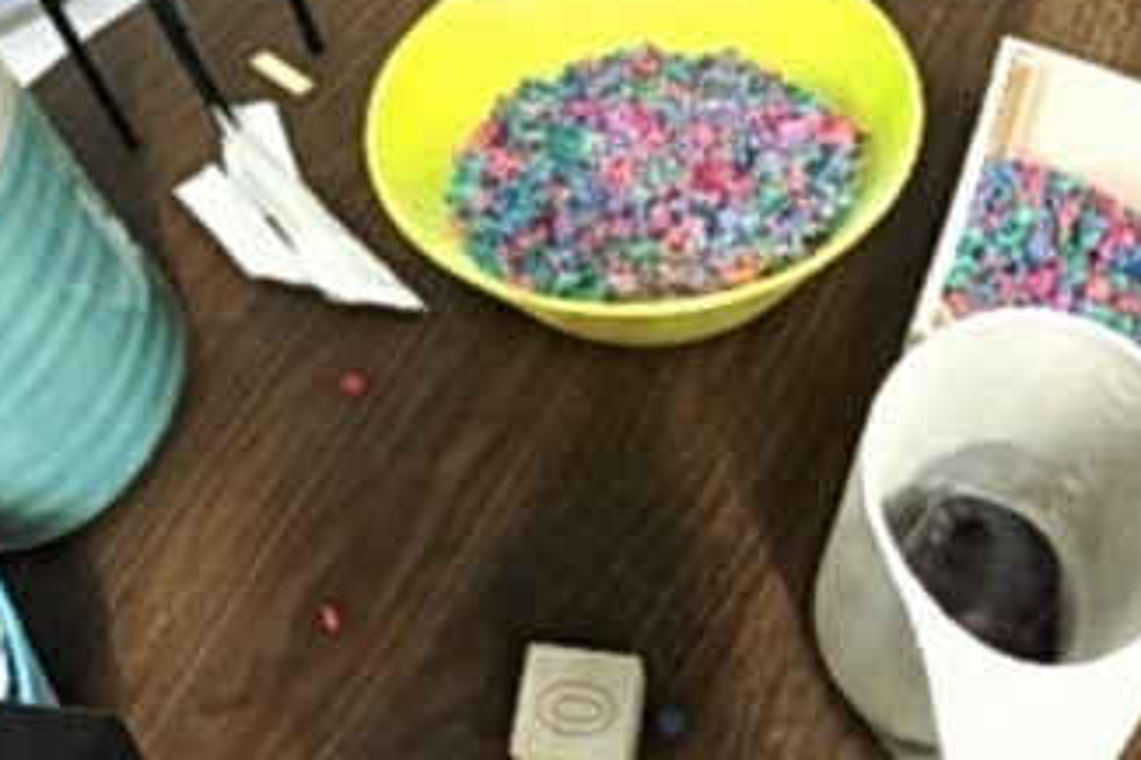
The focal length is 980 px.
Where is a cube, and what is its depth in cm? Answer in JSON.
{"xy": [554, 709], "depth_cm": 24.0}
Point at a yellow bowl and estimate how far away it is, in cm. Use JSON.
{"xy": [750, 15], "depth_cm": 34.2}
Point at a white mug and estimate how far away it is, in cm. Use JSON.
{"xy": [1121, 502], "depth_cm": 21.7}
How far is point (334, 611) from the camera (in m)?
0.29
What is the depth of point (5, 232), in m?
0.24
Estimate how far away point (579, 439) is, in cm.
31.1
